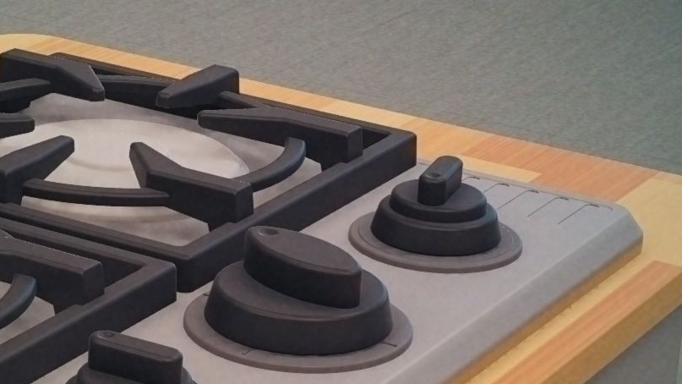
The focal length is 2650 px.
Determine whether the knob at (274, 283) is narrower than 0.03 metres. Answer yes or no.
No.

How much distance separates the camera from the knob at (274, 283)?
0.664 metres or so.

